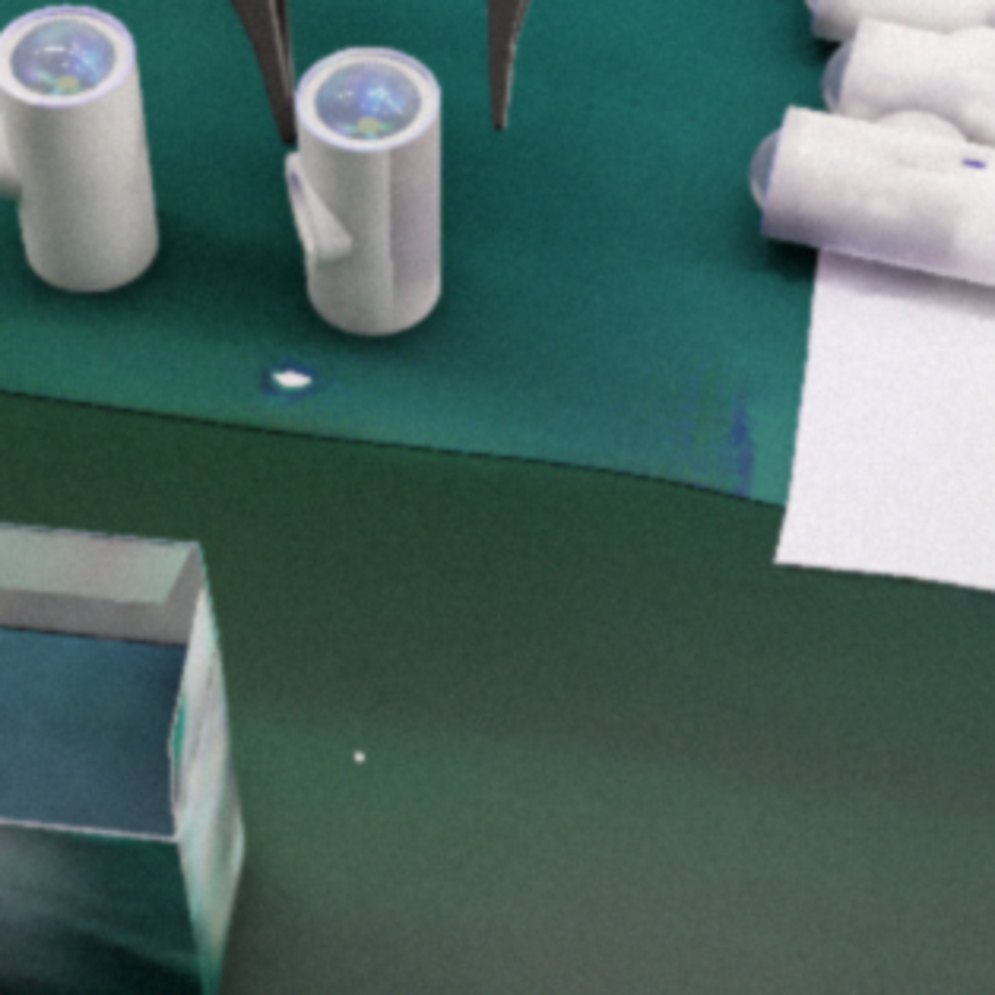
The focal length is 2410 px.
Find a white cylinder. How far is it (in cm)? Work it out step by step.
Pixel: (860, 182)
Endpoints: (882, 259), (914, 111)
Span in the image = √((914 − 882)² + (259 − 111)²) = 151 px
Physical span ≈ 5.7 cm
Distance = focal length × physical span ÷ span in the image = 2410 × 5.7 ÷ 151 = 91.0 cm
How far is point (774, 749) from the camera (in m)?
0.756
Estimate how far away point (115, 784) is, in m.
0.703
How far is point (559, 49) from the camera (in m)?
0.950
